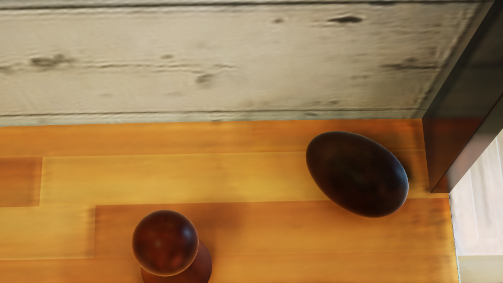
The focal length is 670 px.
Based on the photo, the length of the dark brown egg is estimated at 5.8 cm.
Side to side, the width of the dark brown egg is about 3.9 cm.
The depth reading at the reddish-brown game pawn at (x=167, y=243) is 29.6 cm.
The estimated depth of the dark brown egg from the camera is 34.1 cm.
